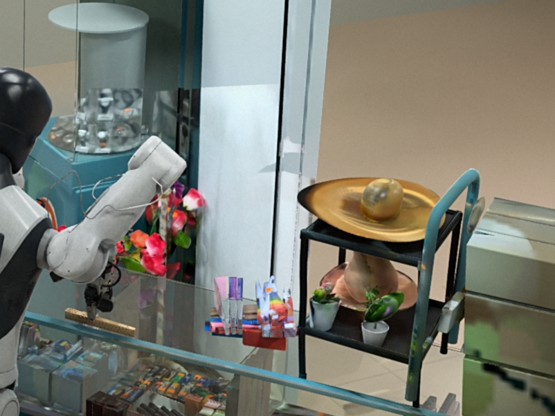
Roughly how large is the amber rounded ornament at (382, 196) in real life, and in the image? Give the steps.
True size: about 10.2 cm
Edges: (382, 178), (382, 220)
Size in pixels = 220 - 178 = 42 px
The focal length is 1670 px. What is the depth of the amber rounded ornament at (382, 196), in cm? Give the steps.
Distance from the camera = focal length * true size / size in pixels = 1670 * 10.2 / 42 = 405.6 cm
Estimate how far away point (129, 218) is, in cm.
389.4
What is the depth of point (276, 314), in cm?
417.3
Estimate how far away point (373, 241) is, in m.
3.910
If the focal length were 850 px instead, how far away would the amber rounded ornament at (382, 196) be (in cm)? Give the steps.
Distance from the camera = focal length * true size / size in pixels = 850 * 10.2 / 42 = 206.4 cm
